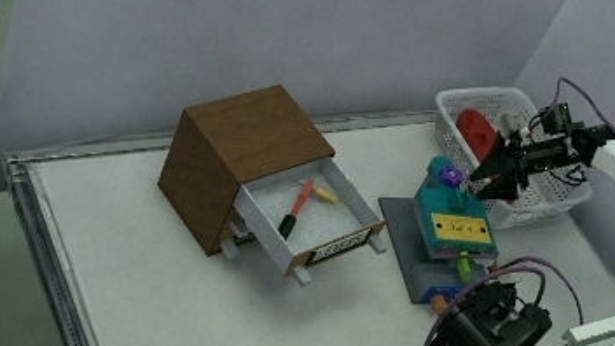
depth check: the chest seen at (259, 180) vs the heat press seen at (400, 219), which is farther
heat press
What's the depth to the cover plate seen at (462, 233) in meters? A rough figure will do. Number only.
2.0
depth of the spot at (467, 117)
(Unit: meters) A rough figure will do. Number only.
2.3
